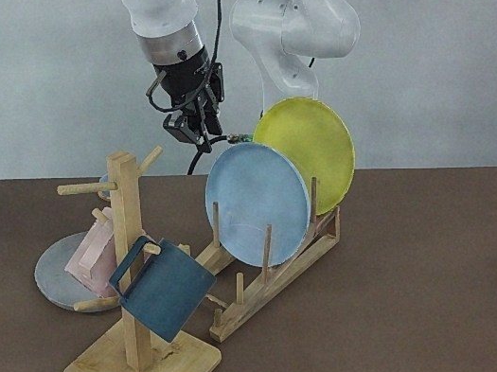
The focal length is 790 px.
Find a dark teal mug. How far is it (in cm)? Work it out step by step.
Location: (177, 296)
Edges: (124, 259), (194, 310)
Size in the image = sqrt((194 - 124)^2 + (310 - 259)^2) = 87 px
Physical size ≈ 10.4 cm
Distance from the camera = focal length * physical size / size in the image = 790 * 10.4 / 87 = 94.4 cm
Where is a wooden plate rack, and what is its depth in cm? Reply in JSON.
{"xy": [246, 307], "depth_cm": 111.5}
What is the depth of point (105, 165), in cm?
211.6
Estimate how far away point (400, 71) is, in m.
1.946
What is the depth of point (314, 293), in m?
1.176
